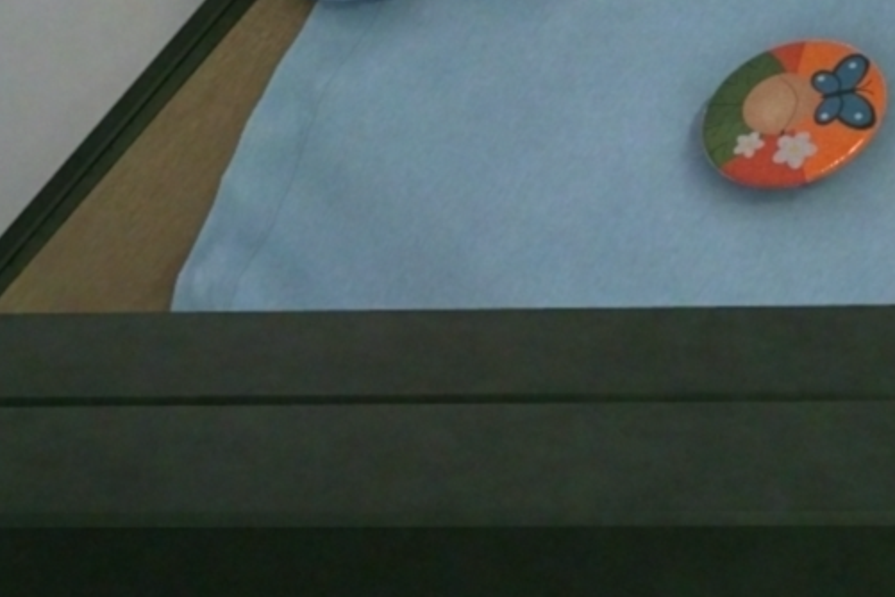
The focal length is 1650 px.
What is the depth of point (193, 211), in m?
0.453
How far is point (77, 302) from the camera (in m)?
0.451
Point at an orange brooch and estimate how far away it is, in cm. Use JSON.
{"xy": [781, 95], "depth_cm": 37.7}
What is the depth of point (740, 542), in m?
0.070
